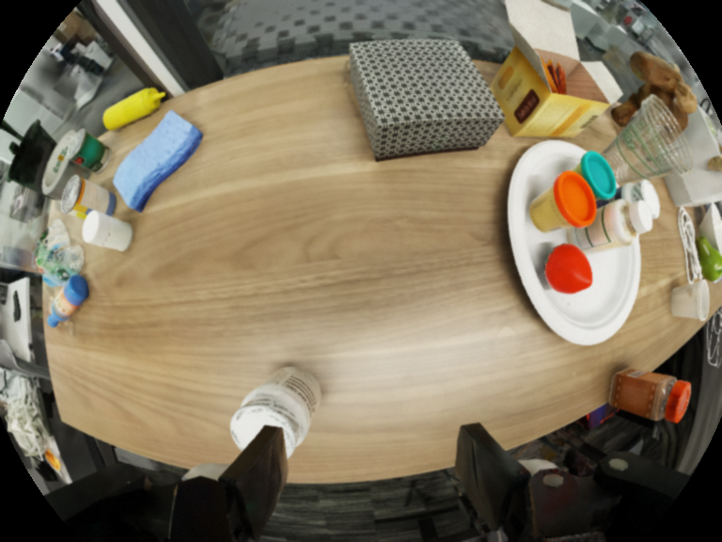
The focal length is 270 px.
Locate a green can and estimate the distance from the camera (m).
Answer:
(98, 151), 0.207 m

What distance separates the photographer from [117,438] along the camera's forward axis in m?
0.192

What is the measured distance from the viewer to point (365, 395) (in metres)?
0.206

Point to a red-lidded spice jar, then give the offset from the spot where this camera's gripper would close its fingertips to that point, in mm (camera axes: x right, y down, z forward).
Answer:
(625, 388), offset (299, 70, 94)

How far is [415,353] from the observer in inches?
8.26

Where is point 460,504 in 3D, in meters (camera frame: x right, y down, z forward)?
(0.166, 0.392, 0.307)

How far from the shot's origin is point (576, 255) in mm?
176

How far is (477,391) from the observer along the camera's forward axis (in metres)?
0.206

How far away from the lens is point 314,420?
20.3cm

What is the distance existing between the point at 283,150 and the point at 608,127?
0.470 m

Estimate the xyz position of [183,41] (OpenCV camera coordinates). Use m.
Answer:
(-0.226, -0.292, 0.197)

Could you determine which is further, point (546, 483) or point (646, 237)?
point (646, 237)

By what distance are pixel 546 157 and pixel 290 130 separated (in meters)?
0.263

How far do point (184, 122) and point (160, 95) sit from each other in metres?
0.094

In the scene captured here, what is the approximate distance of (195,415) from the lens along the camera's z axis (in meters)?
0.201

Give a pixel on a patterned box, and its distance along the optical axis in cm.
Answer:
(408, 104), 17.2 cm

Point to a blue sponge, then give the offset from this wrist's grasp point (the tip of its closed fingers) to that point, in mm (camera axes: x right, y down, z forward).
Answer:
(142,179), offset (-233, -160, 120)

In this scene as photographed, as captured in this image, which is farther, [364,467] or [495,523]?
[364,467]

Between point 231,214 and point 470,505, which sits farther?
point 470,505

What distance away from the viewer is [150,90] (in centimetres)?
21.0

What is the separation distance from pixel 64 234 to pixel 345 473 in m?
0.481

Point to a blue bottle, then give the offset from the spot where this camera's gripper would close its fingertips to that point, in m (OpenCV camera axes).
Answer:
(73, 289), offset (-0.345, -0.043, 0.102)
